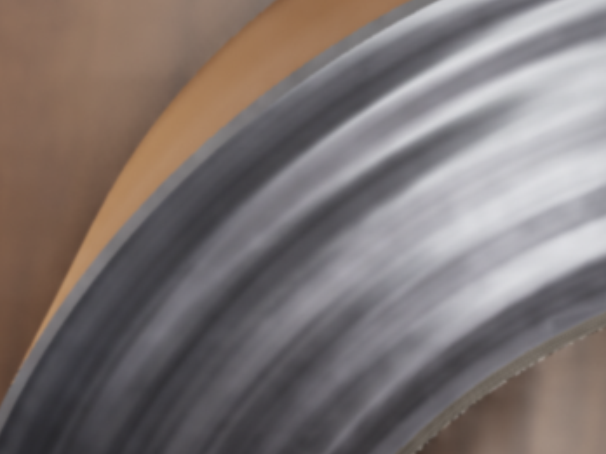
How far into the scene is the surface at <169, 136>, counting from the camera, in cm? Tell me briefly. Relative to the camera, the surface at <169, 136> sits at a depth of 12.0 centimeters.
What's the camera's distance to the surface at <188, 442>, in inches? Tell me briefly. The camera is separated from the surface at <188, 442> by 4.1 inches.
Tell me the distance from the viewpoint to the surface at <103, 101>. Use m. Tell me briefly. The surface at <103, 101> is at a depth of 0.149 meters.
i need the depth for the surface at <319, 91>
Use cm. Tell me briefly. The surface at <319, 91> has a depth from the camera of 9.7 centimeters.
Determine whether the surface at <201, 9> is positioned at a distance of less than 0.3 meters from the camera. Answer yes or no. Yes.
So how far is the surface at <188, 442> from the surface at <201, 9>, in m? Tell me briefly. As the crow flies, the surface at <188, 442> to the surface at <201, 9> is 0.057 meters.
